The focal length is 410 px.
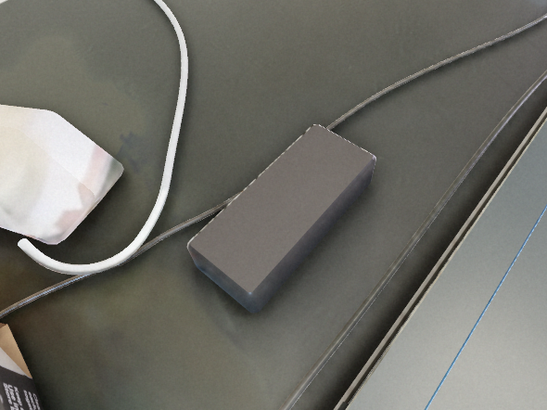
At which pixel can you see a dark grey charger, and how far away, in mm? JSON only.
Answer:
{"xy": [320, 166], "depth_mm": 226}

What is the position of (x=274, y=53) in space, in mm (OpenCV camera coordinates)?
(1, -119, 321)

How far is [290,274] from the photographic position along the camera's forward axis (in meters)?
0.215

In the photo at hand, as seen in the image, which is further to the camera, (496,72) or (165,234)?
(496,72)

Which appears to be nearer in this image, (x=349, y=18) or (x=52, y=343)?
(x=52, y=343)

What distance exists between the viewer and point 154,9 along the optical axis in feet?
1.191

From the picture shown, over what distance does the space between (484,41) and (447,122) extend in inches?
3.93

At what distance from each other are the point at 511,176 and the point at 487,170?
64 mm

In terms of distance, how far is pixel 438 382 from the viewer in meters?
0.144

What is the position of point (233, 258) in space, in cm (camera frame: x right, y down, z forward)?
(-1.9, 2.5, 19.9)

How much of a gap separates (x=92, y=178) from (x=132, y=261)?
0.169 ft

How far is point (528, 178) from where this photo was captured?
0.188 m

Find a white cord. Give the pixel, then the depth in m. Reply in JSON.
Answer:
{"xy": [173, 140], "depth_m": 0.269}

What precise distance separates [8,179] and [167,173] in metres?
0.085

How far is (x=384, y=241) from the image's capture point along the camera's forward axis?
226 millimetres

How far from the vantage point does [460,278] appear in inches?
6.45

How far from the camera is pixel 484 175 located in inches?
9.70

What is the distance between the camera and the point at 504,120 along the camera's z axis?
0.867 feet

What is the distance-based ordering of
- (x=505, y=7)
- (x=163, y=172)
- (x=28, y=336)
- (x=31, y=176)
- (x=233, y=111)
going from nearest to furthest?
(x=28, y=336), (x=31, y=176), (x=163, y=172), (x=233, y=111), (x=505, y=7)
